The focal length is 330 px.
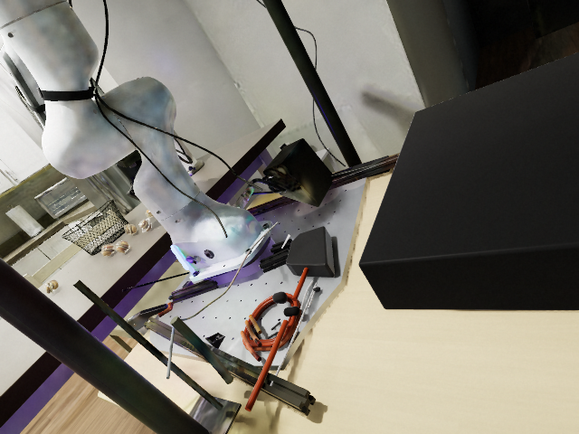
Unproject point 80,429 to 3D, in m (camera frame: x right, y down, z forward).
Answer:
(-1.238, 1.254, 1.959)

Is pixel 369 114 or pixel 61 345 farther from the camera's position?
pixel 369 114

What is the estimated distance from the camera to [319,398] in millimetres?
390

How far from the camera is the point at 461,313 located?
382mm

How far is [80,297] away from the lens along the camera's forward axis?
804mm

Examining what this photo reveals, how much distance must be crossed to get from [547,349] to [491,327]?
0.166ft

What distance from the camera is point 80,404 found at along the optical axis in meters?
2.171

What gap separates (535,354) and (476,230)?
0.126 meters

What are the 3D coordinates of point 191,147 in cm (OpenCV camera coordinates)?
(-50.4, -35.5, 170.2)

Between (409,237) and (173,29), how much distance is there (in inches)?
72.33

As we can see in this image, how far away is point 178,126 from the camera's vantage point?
5.462ft

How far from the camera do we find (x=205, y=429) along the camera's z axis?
426 mm

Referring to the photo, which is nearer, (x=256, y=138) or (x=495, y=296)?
(x=495, y=296)

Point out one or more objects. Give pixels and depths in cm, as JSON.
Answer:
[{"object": "power brick", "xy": [306, 251], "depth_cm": 57.8}, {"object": "orange cord", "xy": [286, 334], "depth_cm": 46.9}, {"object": "black wire mesh basket", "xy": [95, 252], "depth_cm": 111.7}]

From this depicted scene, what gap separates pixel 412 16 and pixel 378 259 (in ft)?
5.901

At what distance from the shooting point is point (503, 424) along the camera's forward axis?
0.281 meters

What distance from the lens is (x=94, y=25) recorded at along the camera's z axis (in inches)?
55.94

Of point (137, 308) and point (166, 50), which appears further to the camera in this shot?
point (166, 50)
